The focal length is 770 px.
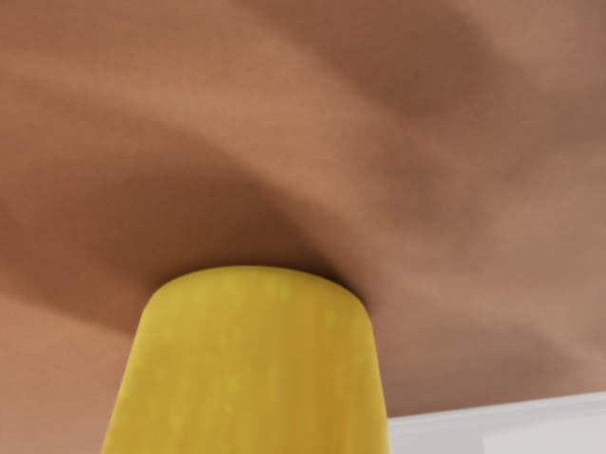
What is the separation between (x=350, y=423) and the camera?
0.151m

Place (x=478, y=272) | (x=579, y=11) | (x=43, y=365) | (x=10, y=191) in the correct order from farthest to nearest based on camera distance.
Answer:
(x=43, y=365) → (x=478, y=272) → (x=10, y=191) → (x=579, y=11)

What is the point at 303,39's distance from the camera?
0.112 meters

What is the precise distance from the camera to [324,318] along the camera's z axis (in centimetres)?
16.3

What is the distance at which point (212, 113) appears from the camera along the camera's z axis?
4.97 inches

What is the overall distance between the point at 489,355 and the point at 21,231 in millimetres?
121

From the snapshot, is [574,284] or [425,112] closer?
[425,112]

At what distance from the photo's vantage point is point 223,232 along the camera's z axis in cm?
15.6

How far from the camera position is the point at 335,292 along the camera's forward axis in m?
0.170

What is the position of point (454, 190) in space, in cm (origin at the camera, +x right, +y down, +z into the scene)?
(2.8, -0.7, 14.2)

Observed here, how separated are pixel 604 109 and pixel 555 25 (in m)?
0.022

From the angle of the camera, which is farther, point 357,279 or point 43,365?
point 43,365

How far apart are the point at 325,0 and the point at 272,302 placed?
73mm

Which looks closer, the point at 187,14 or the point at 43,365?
the point at 187,14

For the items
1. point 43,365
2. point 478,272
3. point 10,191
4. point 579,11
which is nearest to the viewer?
point 579,11

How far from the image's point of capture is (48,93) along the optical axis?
12.3 cm

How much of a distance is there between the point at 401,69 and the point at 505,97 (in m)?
0.018

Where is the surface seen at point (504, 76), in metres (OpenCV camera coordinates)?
(0.031, -0.023, 0.117)

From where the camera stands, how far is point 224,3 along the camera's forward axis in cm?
10.7

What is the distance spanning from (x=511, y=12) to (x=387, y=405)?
0.512 feet

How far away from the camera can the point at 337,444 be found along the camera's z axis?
146mm

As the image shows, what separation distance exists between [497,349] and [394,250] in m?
0.059

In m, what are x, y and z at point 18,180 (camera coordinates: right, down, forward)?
(-0.052, -0.009, 0.143)
